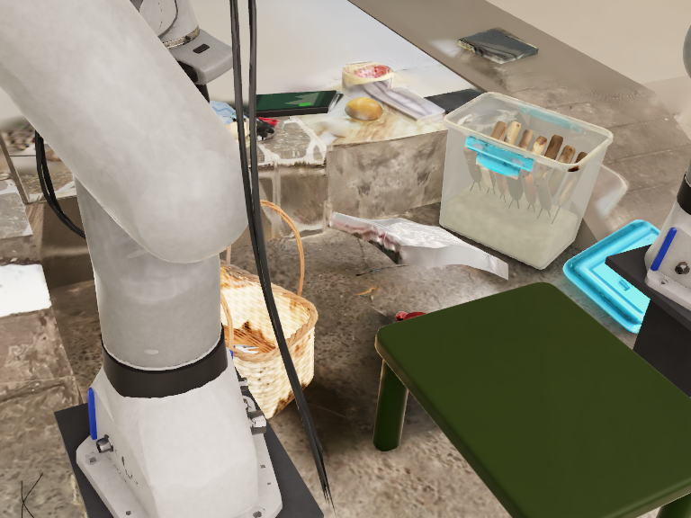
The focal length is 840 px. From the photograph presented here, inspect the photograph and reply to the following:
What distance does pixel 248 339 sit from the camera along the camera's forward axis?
4.157 feet

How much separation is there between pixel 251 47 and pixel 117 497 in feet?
1.522

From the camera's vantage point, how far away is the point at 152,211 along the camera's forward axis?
0.577 metres

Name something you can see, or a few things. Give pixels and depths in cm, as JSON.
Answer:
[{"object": "dark flat rectangular slab", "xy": [482, 45], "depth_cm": 189.4}, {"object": "green stool", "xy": [593, 442], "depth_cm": 89.5}, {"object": "clear plastic bag", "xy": [449, 250], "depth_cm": 127.5}]

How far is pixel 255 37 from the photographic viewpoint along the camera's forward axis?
0.536m

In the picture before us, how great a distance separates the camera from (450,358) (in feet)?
3.251

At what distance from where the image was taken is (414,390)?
0.959m

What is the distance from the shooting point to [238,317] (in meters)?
1.271

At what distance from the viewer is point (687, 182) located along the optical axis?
111.2 centimetres

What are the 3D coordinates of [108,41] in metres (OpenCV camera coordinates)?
(-0.159, -0.145, 0.563)

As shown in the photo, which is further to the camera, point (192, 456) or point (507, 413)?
point (507, 413)

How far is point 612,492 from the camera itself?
0.841 meters

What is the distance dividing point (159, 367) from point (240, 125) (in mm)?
288

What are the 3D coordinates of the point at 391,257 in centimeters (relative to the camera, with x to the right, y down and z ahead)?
(6.9, -0.2, 124.9)

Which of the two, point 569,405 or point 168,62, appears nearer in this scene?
point 168,62

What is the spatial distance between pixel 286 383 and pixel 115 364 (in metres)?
0.410

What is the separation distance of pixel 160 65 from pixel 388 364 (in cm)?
52.2

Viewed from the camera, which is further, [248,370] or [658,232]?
[658,232]
